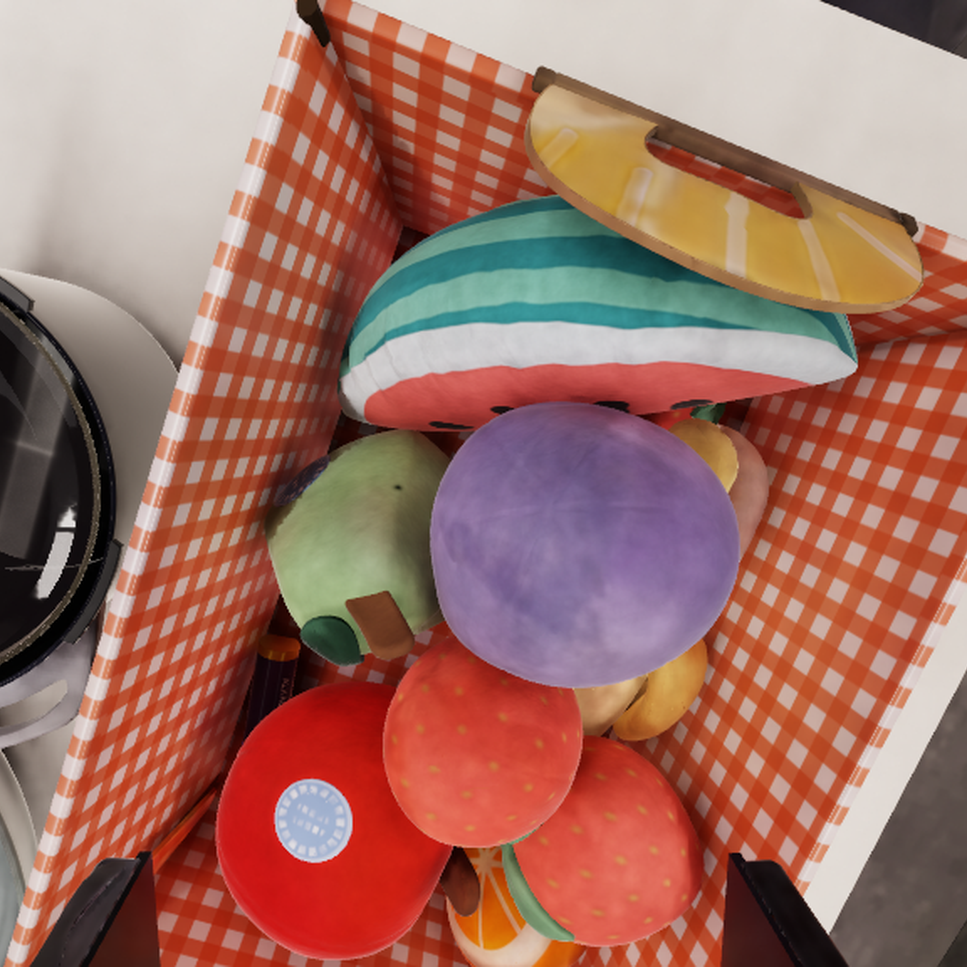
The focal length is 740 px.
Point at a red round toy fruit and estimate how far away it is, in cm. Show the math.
Position in the image: (452, 742)
Edge pixels: (388, 711), (567, 793)
Apparent size = sqrt((567 - 388)^2 + (793 - 711)^2) = 197 px
Physical size ≈ 4.7 cm
Depth = focal length * physical size / apparent size = 740 * 4.7 / 197 = 17.7 cm
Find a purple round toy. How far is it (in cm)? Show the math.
Position in the image: (536, 595)
Edge pixels: (430, 544), (739, 544)
Apparent size = 739 - 430 = 309 px
Physical size ≈ 6.4 cm
Depth = focal length * physical size / apparent size = 740 * 6.4 / 309 = 15.3 cm
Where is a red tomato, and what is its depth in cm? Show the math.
Position in the image: (356, 848)
Edge pixels: (277, 708), (382, 949)
Apparent size = sqrt((382 - 277)^2 + (949 - 708)^2) = 263 px
Physical size ≈ 7.1 cm
Depth = focal length * physical size / apparent size = 740 * 7.1 / 263 = 20.0 cm
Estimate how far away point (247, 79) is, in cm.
23.5
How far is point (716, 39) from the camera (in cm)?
23.3
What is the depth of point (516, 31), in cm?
23.3
